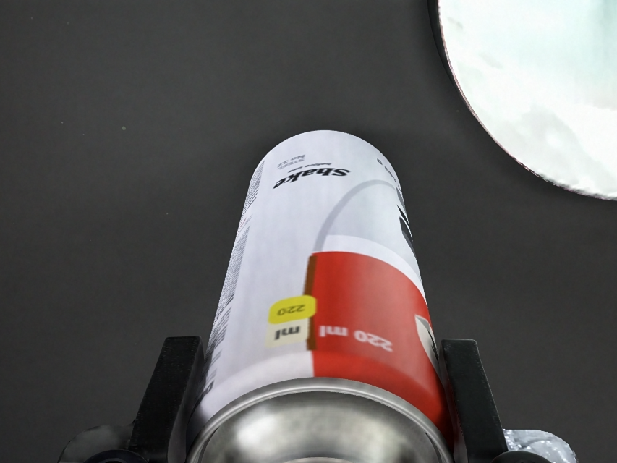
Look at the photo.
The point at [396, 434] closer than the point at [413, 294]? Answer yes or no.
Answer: yes
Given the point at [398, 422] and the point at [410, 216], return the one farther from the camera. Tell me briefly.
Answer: The point at [410, 216].
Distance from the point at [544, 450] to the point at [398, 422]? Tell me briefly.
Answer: About 2.5 centimetres apart.
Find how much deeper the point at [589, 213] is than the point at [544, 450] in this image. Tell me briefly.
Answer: Something like 15.8 centimetres.
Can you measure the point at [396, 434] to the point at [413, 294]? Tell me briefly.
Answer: Just about 4.7 centimetres.
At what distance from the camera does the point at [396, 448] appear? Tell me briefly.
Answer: About 13.3 centimetres.
